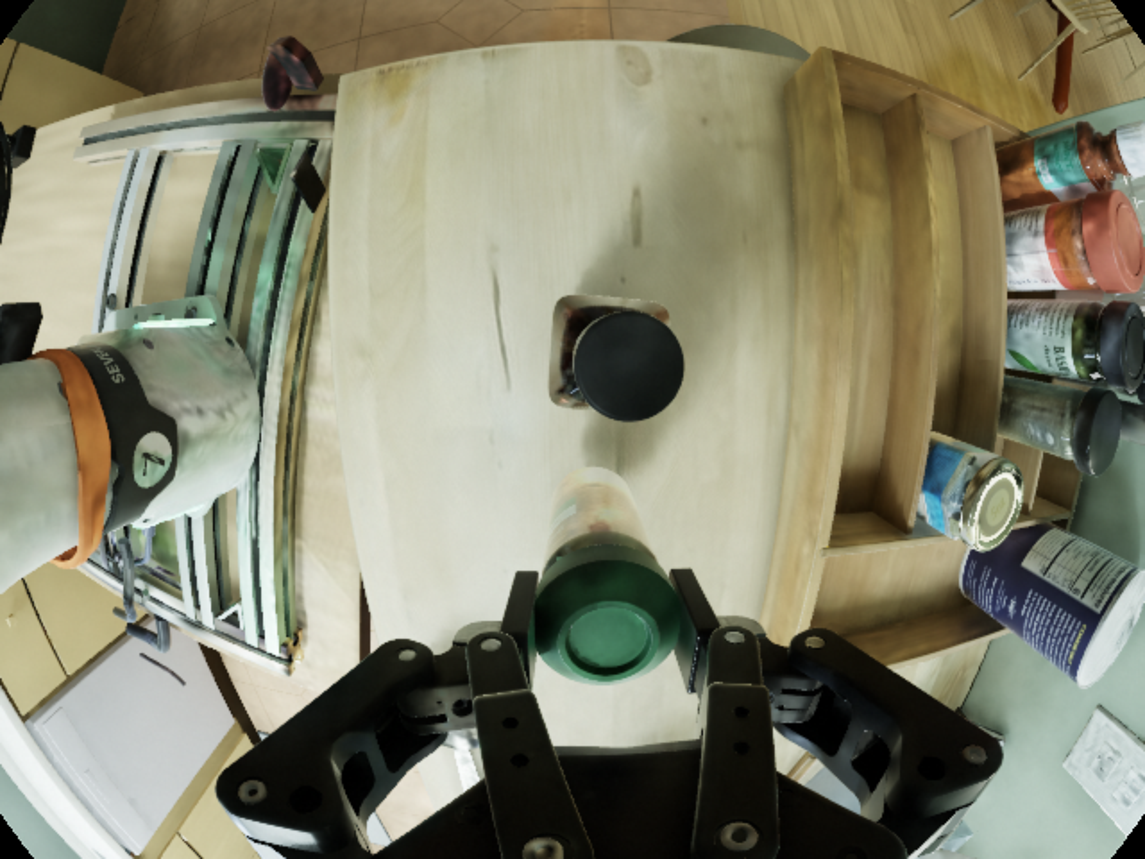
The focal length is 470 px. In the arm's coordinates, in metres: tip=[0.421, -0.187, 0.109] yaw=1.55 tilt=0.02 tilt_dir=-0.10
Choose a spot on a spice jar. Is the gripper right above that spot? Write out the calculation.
Spice jar: at (1029, 247)
Going straight down, the gripper lands at: (592, 500)
Gap right in the picture: about 0.252 m
Gap up in the picture: about 0.151 m
Picture right, in the arm's axes = (cos(yaw), sin(yaw)) = (cos(1.55), sin(1.55)) = (0.021, 1.000)
Picture up, in the arm's axes = (-sin(yaw), cos(yaw)) = (-1.000, 0.021)
Move = gap right * picture right + gap up * picture up = 0.252 * (0.021, 1.000) + 0.151 * (-1.000, 0.021) = (-0.146, 0.255) m
Goal = tip + move = (0.421, -0.187) + (-0.146, 0.255) = (0.275, 0.068) m
Distance to move = sqrt((-0.146)^2 + 0.255^2) = 0.294 m
Lined up (within 0.02 m)? 0.294 >= 0.02, so no
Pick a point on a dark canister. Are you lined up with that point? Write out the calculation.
Dark canister: at (1036, 568)
Going straight down, the gripper lands at: (592, 500)
Gap right in the picture: about 0.292 m
Gap up in the picture: about -0.045 m
Picture right, in the arm's axes = (cos(yaw), sin(yaw)) = (cos(1.55), sin(1.55)) = (0.021, 1.000)
Picture up, in the arm's axes = (-sin(yaw), cos(yaw)) = (-1.000, 0.021)
Move = gap right * picture right + gap up * picture up = 0.292 * (0.021, 1.000) + (-0.045) * (-1.000, 0.021) = (0.051, 0.291) m
Goal = tip + move = (0.421, -0.187) + (0.051, 0.291) = (0.472, 0.104) m
Distance to move = sqrt(0.051^2 + 0.291^2) = 0.295 m
Lined up (within 0.02 m)? 0.295 >= 0.02, so no
